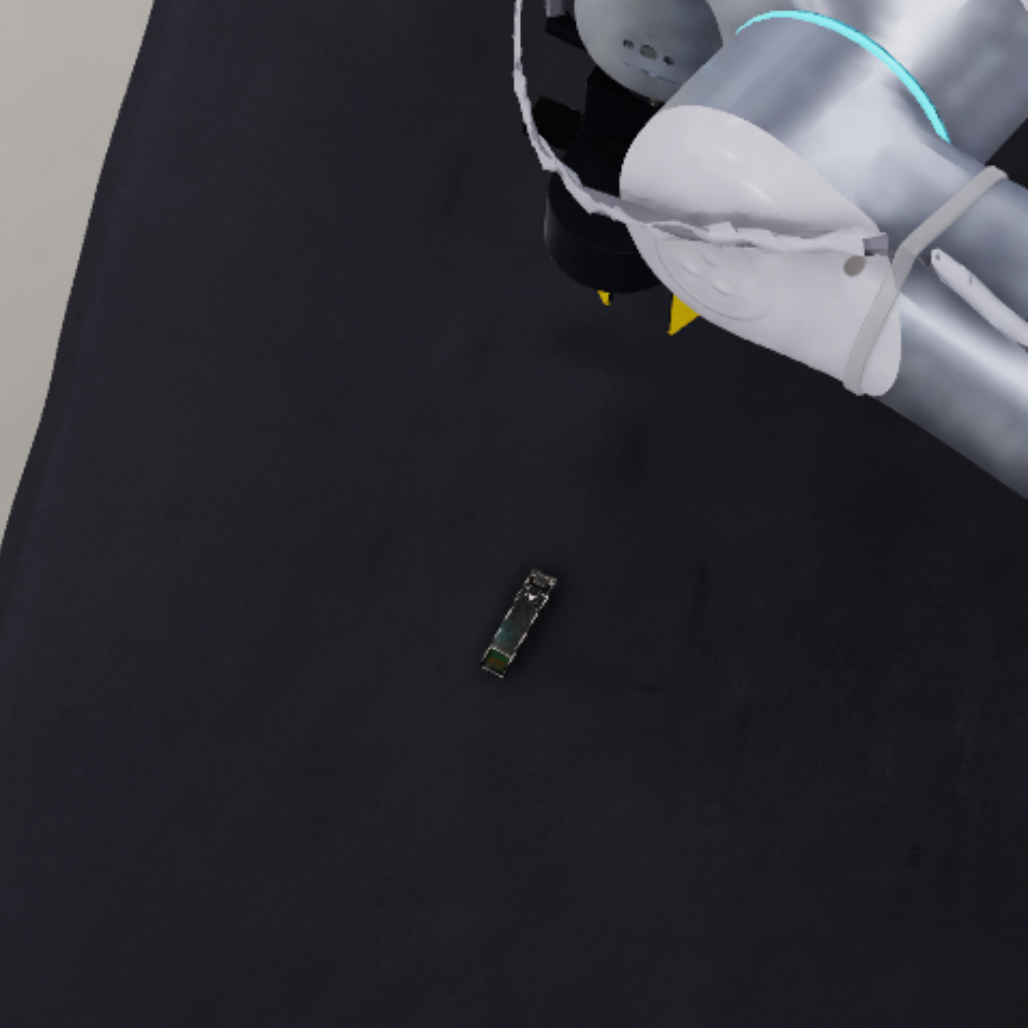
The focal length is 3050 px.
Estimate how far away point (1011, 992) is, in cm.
142.4
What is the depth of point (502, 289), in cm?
160.5
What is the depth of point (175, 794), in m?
1.505
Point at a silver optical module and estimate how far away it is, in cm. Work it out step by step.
Location: (532, 598)
Edges: (491, 673), (546, 574)
Size in pixels = sqrt((546 - 491)^2 + (673 - 574)^2) = 113 px
True size ≈ 5.6 cm
Distance = focal length * true size / size in pixels = 3050 * 5.6 / 113 = 151.2 cm
